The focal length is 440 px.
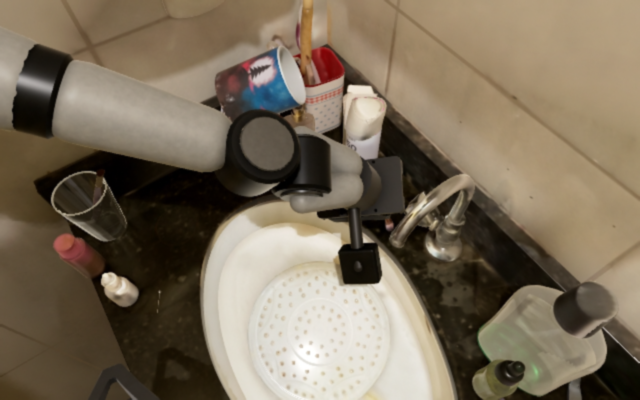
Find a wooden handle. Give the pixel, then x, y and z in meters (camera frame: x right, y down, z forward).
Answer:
[306,26], at (-0.018, -0.236, 0.594)

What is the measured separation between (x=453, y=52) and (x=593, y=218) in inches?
8.70

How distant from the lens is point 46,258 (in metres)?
0.69

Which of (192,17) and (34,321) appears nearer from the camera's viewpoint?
(192,17)

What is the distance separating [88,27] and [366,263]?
1.305ft

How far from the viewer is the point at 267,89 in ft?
1.78

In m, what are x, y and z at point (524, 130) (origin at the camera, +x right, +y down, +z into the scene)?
(0.208, -0.071, 0.444)

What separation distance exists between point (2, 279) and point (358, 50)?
25.22 inches

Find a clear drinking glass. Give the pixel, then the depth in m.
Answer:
(110,227), 0.592 m

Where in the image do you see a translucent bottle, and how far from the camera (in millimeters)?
(527, 328), 414 millimeters

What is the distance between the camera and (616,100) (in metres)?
0.35

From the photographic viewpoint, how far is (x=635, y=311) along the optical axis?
0.44m

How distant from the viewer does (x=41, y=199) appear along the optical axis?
604 mm

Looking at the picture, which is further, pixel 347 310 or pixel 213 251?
pixel 213 251

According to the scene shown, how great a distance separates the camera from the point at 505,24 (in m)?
0.40

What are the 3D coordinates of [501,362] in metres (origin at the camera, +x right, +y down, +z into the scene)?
(0.188, 0.169, 0.454)

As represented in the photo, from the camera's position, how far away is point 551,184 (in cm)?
44.9

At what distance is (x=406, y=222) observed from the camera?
43.4cm

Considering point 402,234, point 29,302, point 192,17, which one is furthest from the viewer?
point 29,302

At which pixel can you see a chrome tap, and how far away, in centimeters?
[412,220], 43.0 centimeters

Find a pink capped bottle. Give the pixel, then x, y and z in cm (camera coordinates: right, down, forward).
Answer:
[95, 264], at (-29.4, 8.4, 57.2)

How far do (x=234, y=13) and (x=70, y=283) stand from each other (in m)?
0.55
